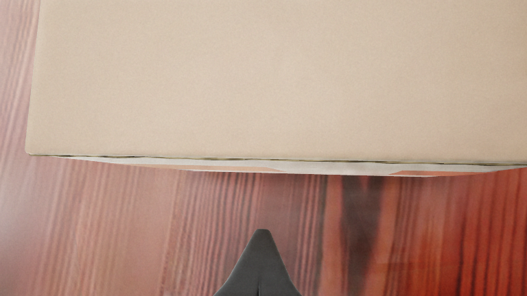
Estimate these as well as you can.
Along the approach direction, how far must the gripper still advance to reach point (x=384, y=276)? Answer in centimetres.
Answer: Something like 3.8 centimetres.
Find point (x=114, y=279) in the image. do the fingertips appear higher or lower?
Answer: The fingertips are higher in the image.
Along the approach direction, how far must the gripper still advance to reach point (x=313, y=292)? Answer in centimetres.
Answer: Something like 3.9 centimetres.
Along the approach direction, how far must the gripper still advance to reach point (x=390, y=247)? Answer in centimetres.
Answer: Something like 4.6 centimetres.
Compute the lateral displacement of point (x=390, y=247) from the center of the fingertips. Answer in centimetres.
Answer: Estimate: 6.8 centimetres right.
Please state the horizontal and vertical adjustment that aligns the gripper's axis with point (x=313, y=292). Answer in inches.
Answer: Go 1.1 inches right and 3.0 inches down.
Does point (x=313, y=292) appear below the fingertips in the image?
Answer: Yes.
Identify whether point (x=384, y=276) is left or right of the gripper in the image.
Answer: Right.
